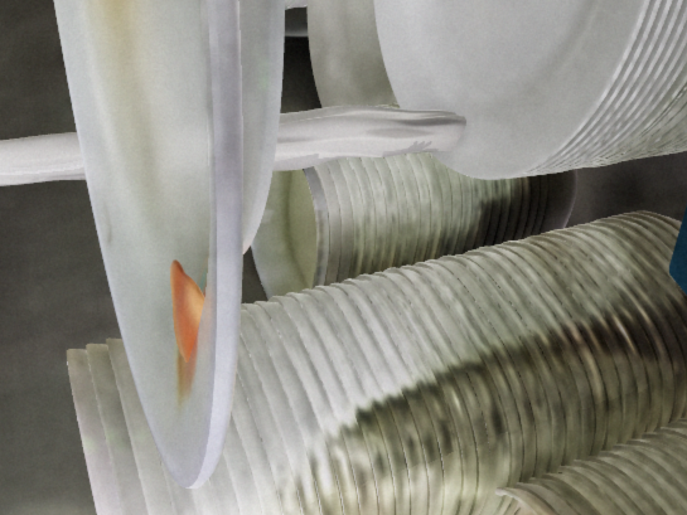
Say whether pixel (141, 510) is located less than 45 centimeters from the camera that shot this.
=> Yes
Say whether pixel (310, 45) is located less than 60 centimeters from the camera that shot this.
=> No
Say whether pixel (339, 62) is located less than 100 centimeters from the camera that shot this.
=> Yes
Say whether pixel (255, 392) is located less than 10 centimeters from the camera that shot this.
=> No
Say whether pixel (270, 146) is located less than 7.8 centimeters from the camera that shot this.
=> No
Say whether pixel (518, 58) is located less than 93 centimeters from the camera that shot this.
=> Yes
